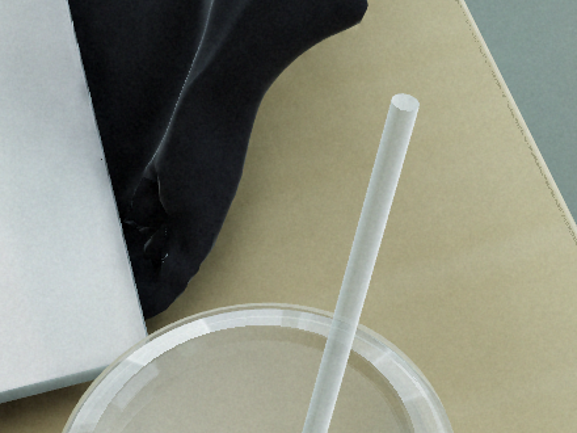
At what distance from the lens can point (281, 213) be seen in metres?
0.607

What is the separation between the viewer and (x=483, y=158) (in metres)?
0.612

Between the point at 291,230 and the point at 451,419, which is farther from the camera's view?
the point at 291,230

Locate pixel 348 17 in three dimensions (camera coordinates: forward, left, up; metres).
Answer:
(0.582, -0.019, 0.065)

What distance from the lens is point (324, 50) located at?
0.649m

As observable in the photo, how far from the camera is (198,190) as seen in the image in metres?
0.581

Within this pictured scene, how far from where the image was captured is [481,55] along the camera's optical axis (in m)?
0.640

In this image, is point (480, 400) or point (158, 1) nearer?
point (480, 400)

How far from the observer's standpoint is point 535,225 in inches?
23.33

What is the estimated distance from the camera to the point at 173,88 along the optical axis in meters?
0.616

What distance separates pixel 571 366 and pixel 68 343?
0.516 ft

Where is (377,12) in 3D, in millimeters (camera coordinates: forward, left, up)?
(658, -33, 75)

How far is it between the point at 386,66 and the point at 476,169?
0.058m

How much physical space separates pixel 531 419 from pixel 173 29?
186 mm

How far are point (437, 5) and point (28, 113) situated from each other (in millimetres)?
155

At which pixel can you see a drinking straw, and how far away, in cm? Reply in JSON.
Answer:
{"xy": [327, 377], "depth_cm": 39.5}

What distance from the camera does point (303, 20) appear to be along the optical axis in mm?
578

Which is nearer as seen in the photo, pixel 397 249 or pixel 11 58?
pixel 397 249
